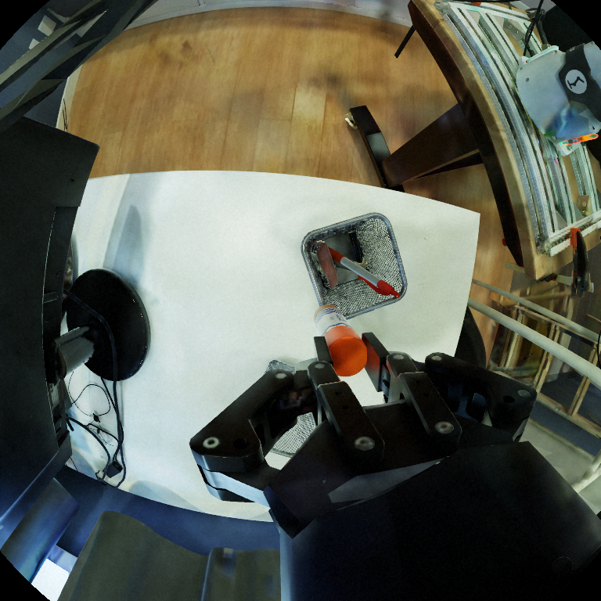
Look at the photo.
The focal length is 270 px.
Operator: The black adapter at [112, 469] to the black cable at [64, 292], how far?
Robot: 46.4 centimetres
Operator: The grey mesh organiser at [340, 239] to the red pocket knife at [325, 264], how far?
Robot: 7.0 centimetres
Operator: Pixel [249, 90] to the white cylindrical container at [323, 314], how far?
Robot: 119.8 centimetres
Operator: Pixel [386, 170] to pixel [444, 94], how far?
Robot: 70.2 centimetres
Operator: Pixel [82, 480] to pixel [225, 11], how far?
Robot: 207.7 centimetres
Operator: Pixel [278, 187] to pixel [213, 560], how far?
Robot: 66.2 centimetres
